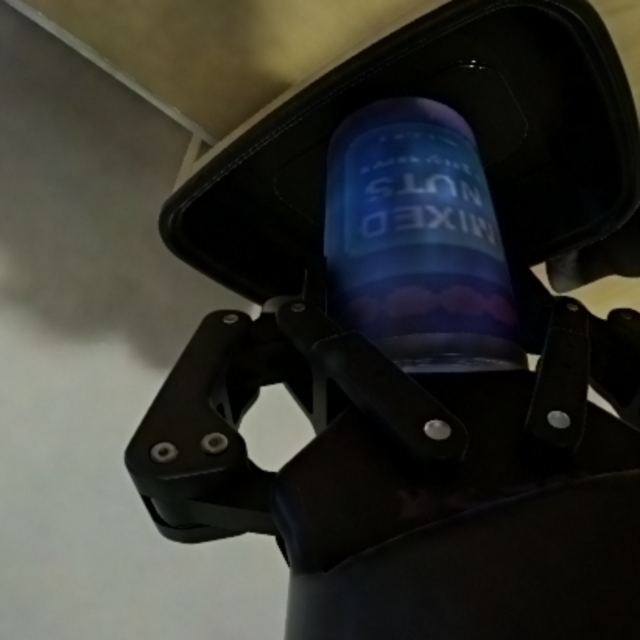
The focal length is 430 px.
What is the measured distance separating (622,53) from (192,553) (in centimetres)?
40.4

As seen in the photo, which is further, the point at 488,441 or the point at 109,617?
the point at 109,617

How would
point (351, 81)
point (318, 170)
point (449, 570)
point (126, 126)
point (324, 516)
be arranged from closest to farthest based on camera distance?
1. point (449, 570)
2. point (324, 516)
3. point (351, 81)
4. point (318, 170)
5. point (126, 126)

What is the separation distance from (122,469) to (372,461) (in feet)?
0.807

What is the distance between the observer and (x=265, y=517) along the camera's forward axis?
0.074 meters

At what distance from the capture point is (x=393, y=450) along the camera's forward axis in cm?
7.7

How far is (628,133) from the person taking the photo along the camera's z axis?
0.412 ft

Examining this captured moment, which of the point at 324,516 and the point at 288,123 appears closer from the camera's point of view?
the point at 324,516

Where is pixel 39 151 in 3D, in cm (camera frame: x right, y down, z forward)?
(-20.8, -11.6, 24.9)

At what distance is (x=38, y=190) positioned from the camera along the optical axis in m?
0.246

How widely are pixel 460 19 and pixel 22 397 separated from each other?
0.287 meters

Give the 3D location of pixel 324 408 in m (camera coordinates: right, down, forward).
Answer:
(0.001, 0.022, 0.103)

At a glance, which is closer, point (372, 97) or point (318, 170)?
point (372, 97)

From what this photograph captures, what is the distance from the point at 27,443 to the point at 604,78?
337mm

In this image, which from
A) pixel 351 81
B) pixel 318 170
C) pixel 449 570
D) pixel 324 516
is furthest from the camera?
pixel 318 170

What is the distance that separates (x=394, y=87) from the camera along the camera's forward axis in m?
0.165

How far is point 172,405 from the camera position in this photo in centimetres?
8.5

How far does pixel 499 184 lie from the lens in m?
0.214

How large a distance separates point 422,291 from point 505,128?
115 mm

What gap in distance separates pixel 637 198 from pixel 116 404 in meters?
0.330

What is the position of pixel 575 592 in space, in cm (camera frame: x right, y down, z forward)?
(2.3, 2.6, 2.9)

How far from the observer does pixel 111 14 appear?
0.160 metres

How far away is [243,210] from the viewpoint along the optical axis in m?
0.242
